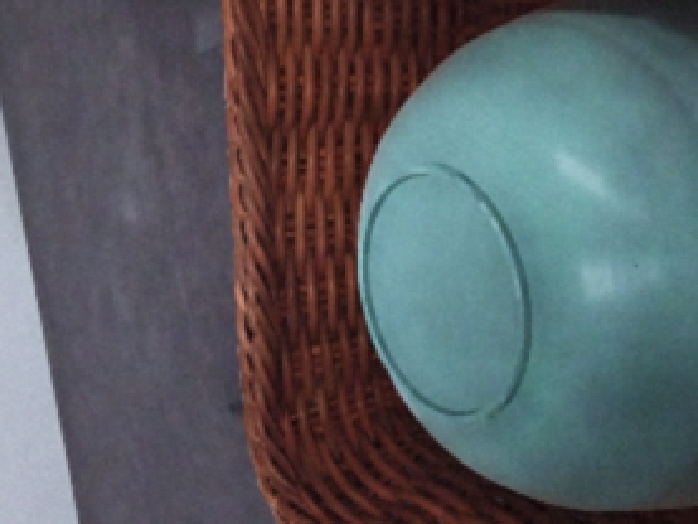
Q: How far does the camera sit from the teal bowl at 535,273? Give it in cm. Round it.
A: Around 20 centimeters
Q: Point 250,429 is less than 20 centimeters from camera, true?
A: No
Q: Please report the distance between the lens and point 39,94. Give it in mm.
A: Around 623 millimeters
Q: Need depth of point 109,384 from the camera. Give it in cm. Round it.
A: Around 61 centimeters
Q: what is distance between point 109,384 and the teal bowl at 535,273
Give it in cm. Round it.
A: Around 45 centimeters
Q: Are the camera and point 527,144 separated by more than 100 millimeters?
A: Yes
